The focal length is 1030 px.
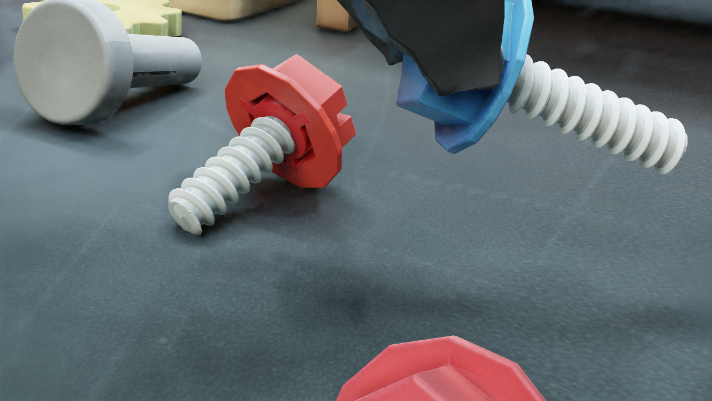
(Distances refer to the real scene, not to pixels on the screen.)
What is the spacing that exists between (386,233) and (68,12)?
0.104 m

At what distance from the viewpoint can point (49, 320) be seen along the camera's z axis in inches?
7.58

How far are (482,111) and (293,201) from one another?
0.073 m

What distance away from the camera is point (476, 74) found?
0.180 m

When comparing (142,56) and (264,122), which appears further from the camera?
(142,56)

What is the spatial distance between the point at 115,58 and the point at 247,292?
0.295 feet

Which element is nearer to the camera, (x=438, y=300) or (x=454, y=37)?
(x=454, y=37)

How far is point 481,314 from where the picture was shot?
0.681ft

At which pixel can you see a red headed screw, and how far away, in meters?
(269, 107), 0.242 meters

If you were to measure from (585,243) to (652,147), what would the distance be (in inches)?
1.57

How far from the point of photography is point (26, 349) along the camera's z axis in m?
0.183

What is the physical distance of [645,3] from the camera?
48.3cm

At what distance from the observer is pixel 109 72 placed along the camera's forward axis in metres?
0.266

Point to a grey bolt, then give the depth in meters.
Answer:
(54, 67), 0.273 meters

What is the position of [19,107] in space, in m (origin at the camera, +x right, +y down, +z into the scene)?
(-0.095, -0.026, 0.293)

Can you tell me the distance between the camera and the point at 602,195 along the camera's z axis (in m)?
0.269

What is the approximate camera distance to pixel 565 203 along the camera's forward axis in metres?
0.262

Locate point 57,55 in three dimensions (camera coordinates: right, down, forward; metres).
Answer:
(-0.079, -0.038, 0.272)

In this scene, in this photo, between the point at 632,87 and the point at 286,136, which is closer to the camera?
the point at 286,136
